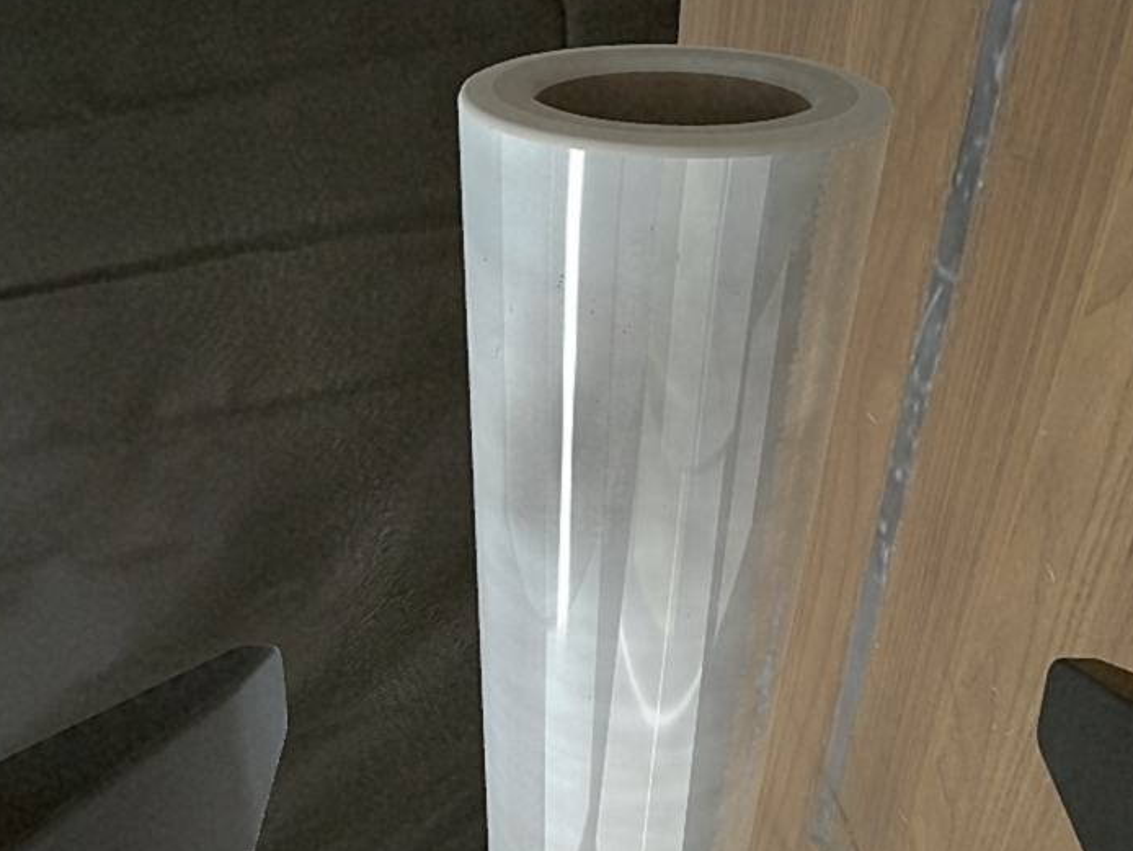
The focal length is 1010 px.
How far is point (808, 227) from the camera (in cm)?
9.2
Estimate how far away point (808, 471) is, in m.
0.113
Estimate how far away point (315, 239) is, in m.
0.627
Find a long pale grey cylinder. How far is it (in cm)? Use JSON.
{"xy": [660, 381], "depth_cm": 9.8}
